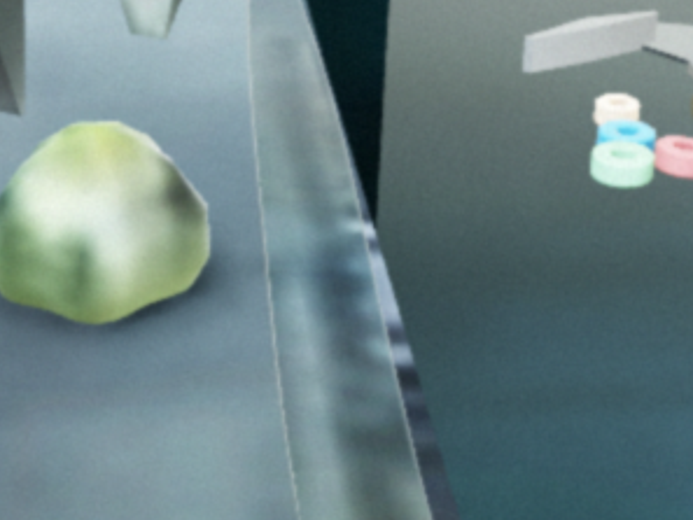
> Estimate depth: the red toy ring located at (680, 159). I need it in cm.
95 centimetres
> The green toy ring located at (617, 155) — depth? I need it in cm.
96 centimetres
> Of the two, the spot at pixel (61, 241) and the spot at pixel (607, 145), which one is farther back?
the spot at pixel (607, 145)
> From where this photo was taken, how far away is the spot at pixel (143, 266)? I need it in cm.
37 centimetres
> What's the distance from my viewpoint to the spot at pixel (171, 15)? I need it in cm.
38 centimetres
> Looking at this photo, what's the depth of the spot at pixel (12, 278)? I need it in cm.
37 centimetres
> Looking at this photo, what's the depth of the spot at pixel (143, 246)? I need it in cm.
37 centimetres
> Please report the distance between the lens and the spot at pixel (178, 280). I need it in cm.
38 centimetres
